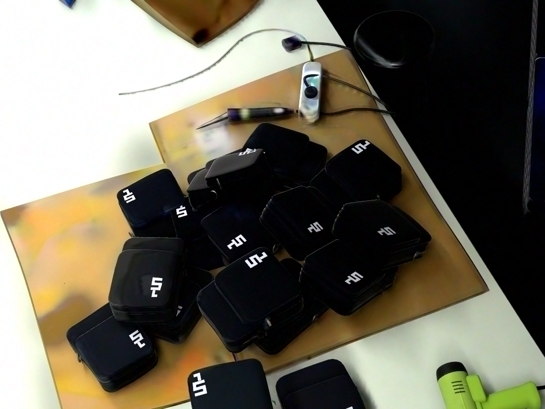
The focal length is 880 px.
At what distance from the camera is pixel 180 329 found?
176.4 cm

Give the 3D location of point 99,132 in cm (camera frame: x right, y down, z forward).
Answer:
(-43.0, -18.0, 220.1)

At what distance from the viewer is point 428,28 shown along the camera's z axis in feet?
9.01

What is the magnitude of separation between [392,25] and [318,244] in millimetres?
1186

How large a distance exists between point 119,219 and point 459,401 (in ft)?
2.84

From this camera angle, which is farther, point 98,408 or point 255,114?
point 255,114

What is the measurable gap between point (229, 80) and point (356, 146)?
454 millimetres

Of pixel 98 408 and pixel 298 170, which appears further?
pixel 298 170

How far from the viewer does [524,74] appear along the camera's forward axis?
10.426 ft

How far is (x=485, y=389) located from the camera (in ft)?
5.50

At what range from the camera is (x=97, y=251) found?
196.9cm

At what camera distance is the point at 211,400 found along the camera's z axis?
150.3 centimetres

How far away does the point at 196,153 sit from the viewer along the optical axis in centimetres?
211.9

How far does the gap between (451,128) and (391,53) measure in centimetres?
48.7

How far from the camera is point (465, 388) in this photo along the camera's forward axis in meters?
1.62

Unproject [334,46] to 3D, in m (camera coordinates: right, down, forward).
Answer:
(0.162, -0.411, 2.298)

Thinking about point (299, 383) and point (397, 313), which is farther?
point (397, 313)
